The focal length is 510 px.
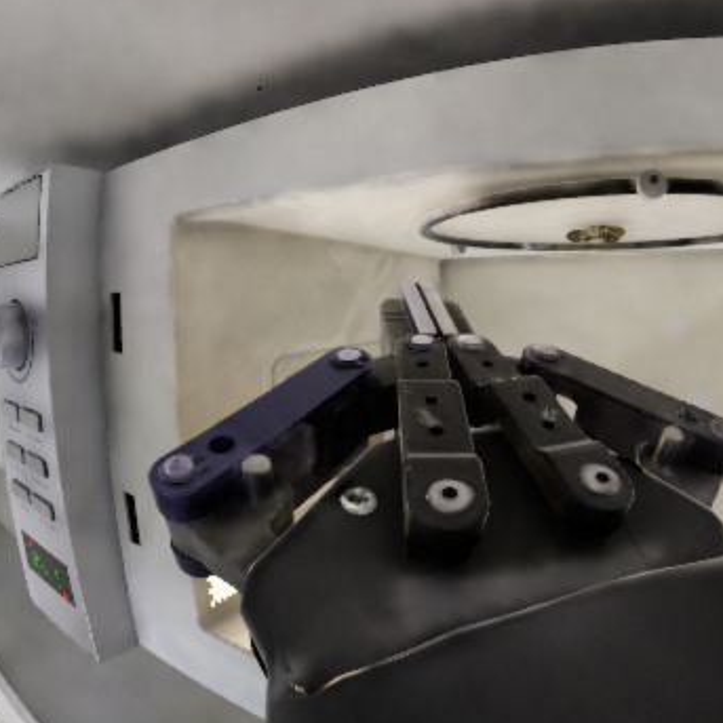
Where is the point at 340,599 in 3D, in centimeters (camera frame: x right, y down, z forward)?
(-0.2, 3.3, 6.5)

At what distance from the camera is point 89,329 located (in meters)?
0.199

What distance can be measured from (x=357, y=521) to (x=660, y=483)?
57mm

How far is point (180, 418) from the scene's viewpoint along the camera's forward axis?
0.601ft

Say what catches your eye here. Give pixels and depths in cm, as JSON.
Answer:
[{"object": "black ring", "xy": [658, 184], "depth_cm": 10.9}]

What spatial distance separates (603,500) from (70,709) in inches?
32.51

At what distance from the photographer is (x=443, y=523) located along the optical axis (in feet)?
0.217

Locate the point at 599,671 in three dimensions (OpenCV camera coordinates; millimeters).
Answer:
(19, 25, 32)

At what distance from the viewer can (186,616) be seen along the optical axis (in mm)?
196

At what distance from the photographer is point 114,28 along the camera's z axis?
0.330ft

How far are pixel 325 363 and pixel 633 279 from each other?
0.310 metres

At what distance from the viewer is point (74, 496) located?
0.637 ft

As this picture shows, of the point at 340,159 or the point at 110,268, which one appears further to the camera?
the point at 110,268

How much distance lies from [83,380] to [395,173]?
0.159 m

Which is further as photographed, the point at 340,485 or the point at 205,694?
the point at 205,694

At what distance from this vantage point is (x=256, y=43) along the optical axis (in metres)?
0.120

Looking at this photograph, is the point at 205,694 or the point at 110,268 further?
the point at 205,694

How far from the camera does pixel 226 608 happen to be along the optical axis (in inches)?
8.12
